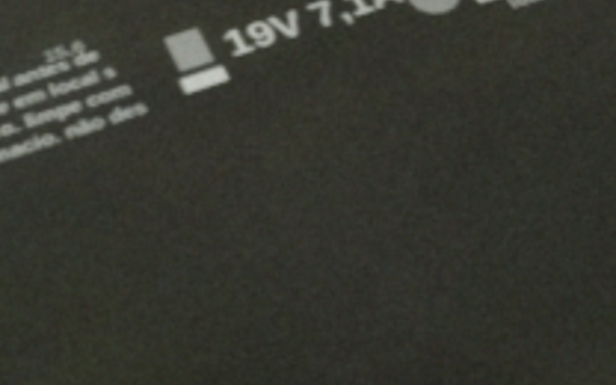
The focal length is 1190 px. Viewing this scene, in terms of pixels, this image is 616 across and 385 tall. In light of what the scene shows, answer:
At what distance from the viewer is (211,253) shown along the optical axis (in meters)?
0.122

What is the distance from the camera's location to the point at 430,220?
12.4 centimetres

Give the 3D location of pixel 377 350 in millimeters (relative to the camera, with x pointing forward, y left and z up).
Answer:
(116, -7, -15)

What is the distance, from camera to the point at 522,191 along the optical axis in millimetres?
126

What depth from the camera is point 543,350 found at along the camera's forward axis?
0.381 feet

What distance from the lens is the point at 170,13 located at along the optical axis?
140 millimetres

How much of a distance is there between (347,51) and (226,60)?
0.014m

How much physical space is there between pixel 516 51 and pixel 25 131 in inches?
2.23

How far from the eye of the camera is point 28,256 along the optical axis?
0.121 meters

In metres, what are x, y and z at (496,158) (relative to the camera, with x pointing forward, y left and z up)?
(0.129, -0.020, 0.004)

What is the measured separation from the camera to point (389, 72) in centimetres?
13.5

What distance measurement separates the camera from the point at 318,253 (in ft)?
0.399

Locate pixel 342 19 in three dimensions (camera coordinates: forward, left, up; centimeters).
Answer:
(14.0, -0.4, 2.1)

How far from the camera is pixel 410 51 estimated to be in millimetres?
137
